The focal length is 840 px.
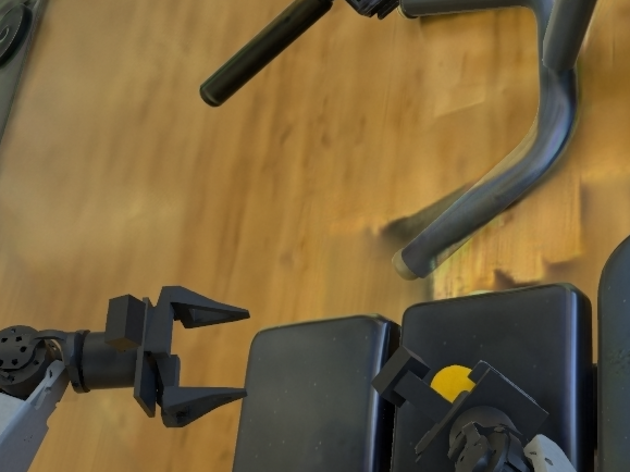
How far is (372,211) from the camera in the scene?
67.80 inches

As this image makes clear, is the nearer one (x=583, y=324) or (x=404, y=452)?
(x=583, y=324)

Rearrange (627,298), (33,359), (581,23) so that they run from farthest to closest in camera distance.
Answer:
1. (581,23)
2. (33,359)
3. (627,298)

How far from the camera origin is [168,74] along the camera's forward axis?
2.572 m

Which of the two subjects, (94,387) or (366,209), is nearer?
(94,387)

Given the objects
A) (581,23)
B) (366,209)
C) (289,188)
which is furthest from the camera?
(289,188)

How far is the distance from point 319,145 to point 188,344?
55.3 cm

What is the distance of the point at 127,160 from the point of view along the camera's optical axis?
2544 mm

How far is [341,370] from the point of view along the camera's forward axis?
967mm

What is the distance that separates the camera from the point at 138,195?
2.422 meters

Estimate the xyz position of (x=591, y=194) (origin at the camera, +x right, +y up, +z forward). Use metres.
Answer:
(0.460, 0.070, 1.362)

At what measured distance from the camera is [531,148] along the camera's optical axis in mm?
1408

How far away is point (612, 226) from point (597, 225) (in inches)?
1.01

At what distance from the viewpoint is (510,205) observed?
1474 mm

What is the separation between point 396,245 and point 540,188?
0.323 metres

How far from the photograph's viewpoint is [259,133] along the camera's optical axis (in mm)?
2116

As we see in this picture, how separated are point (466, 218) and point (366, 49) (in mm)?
640

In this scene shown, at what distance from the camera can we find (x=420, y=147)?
1691 mm

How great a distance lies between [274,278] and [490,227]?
1.838ft

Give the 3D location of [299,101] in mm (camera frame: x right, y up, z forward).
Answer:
(-36, 326, 2045)

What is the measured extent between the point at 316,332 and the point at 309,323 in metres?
0.019

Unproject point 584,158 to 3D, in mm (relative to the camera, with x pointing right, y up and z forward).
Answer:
(461, 133, 1397)
